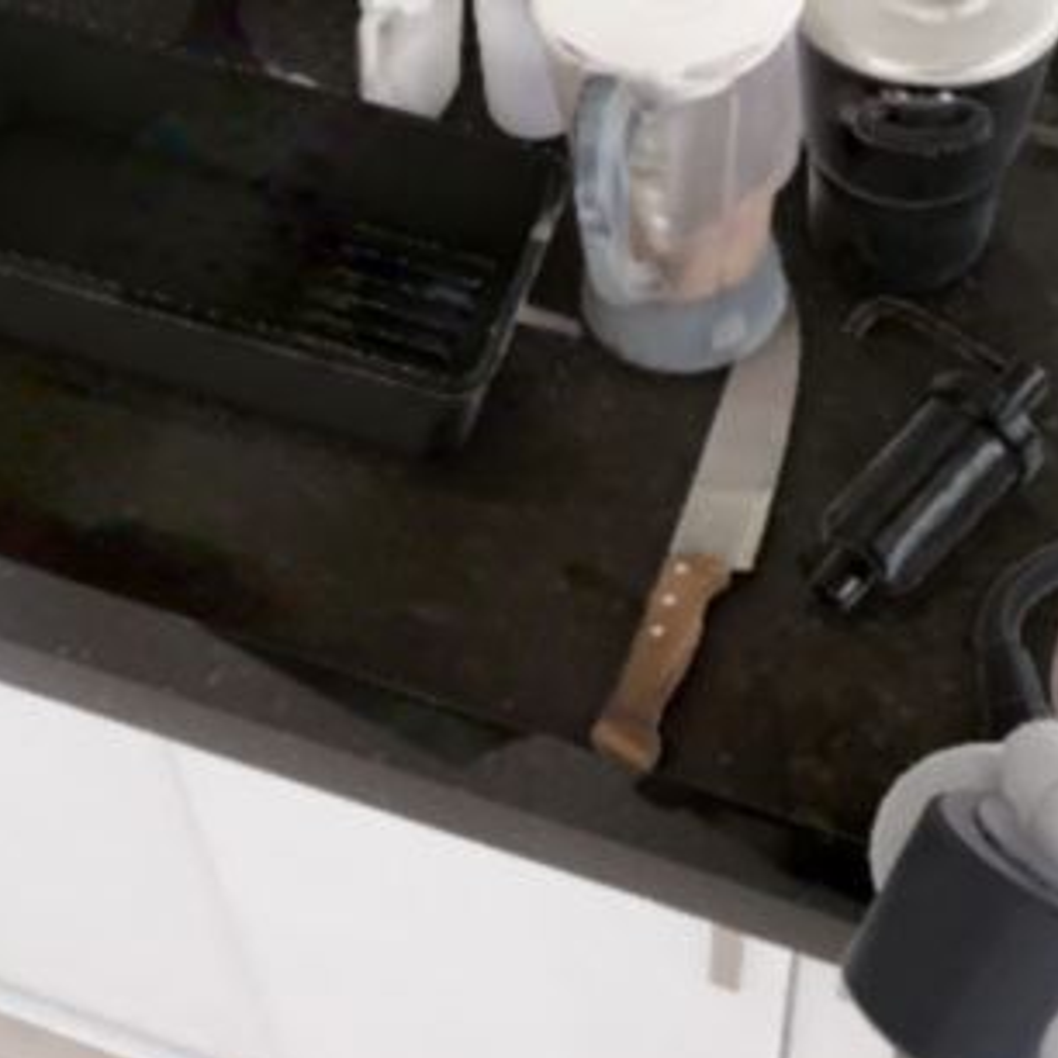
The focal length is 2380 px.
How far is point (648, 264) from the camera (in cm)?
124.4
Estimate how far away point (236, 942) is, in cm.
170.1
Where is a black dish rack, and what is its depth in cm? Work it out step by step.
Position in the image: (316, 202)
Edges: (127, 373), (219, 58)
Apparent size = √((219 - 127)² + (373 - 58)²) = 328 px
Real size ≈ 18.5 cm
Distance from the camera = focal length × real size / apparent size = 2380 × 18.5 / 328 = 134.2 cm
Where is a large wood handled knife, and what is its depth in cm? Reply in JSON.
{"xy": [707, 551], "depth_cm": 124.5}
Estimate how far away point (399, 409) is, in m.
1.251
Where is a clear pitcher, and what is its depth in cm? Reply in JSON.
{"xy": [696, 295], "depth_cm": 127.2}
